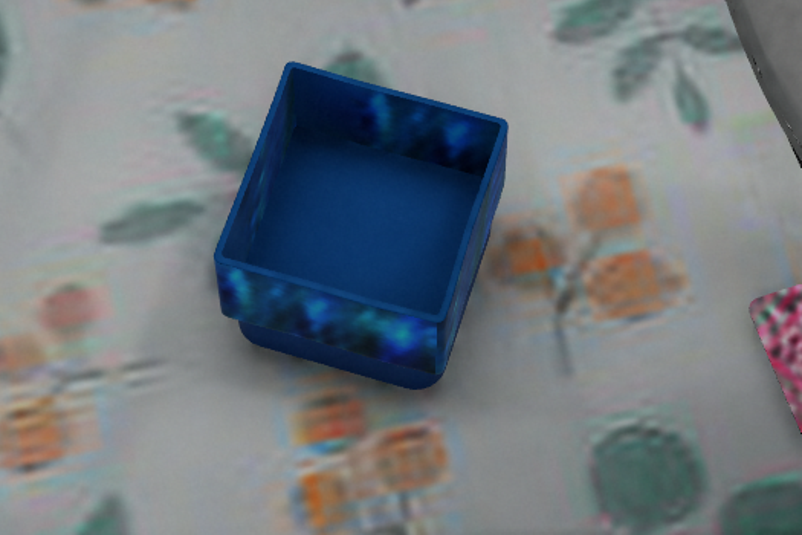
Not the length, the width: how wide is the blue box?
I'd put it at 6.8 cm.

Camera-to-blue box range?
The blue box sits about 89.9 cm away.

